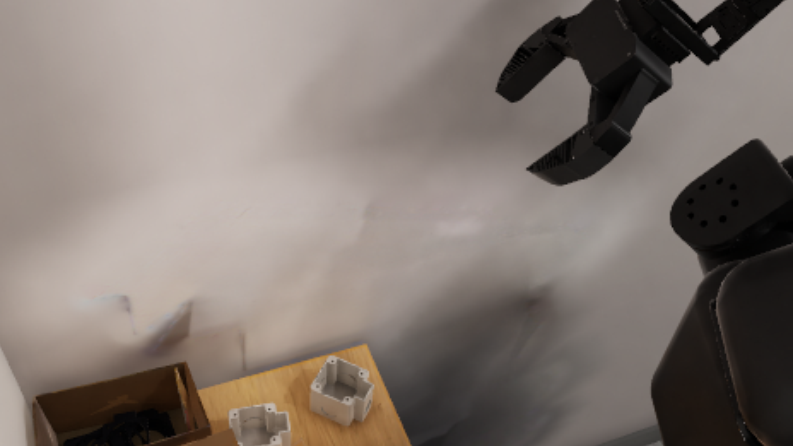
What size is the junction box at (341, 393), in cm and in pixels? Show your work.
Physical size ≈ 7.6 cm
Edges: (330, 420), (354, 364)
Size in pixels = √((354 − 330)² + (420 − 364)²) = 61 px
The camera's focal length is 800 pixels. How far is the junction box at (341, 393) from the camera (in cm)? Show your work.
Distance = focal length × physical size ÷ size in pixels = 800 × 7.6 ÷ 61 = 99.7 cm
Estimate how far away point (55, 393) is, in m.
0.893
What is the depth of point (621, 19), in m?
0.611
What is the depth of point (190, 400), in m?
0.978
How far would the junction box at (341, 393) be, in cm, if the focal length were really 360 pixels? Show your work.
Distance = focal length × physical size ÷ size in pixels = 360 × 7.6 ÷ 61 = 44.9 cm
